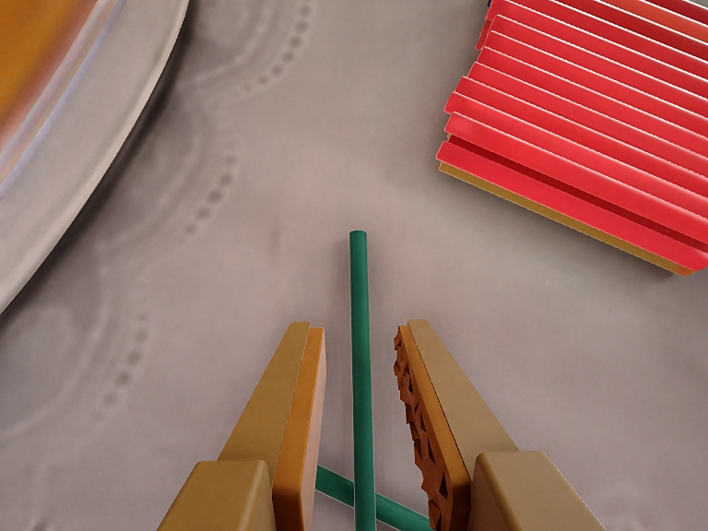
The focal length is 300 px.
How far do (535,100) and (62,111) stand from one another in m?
0.11

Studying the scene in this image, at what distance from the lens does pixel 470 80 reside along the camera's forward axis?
77 mm

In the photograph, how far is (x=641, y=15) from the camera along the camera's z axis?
0.08 metres

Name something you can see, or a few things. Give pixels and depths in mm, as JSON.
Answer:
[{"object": "red stick", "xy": [666, 36], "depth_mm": 79}, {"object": "green stick", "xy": [366, 491], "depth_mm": 69}]

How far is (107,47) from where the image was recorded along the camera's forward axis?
0.221 feet

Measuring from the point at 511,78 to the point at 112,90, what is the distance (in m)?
0.10

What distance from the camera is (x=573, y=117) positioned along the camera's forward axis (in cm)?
7.7

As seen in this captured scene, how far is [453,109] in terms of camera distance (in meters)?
0.08

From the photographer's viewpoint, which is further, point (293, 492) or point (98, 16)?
point (98, 16)

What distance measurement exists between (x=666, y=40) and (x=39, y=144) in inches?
6.12

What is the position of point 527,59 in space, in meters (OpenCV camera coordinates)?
(0.046, -0.055, 0.079)

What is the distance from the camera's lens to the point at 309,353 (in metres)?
0.05

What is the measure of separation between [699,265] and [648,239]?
15 millimetres

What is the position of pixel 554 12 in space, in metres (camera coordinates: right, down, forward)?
(0.054, -0.068, 0.081)

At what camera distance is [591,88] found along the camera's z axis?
7.9 cm

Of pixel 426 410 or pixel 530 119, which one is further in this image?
pixel 530 119

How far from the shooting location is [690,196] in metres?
0.07
